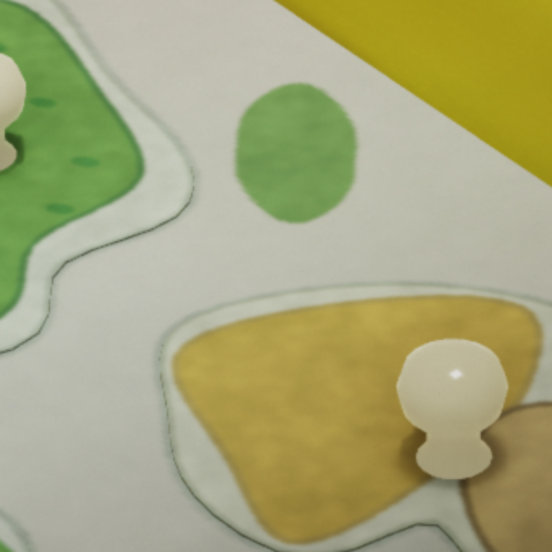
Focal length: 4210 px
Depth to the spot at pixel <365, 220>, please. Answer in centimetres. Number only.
47.9
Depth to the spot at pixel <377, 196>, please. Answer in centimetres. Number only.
48.3
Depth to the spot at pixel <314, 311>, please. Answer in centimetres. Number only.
46.4
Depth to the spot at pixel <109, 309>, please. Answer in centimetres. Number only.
46.7
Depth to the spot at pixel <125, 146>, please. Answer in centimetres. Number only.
49.4
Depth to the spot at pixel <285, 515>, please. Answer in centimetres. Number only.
43.4
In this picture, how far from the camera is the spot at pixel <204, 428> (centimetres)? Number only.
44.7
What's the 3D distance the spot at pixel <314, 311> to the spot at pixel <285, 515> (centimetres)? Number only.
3.7
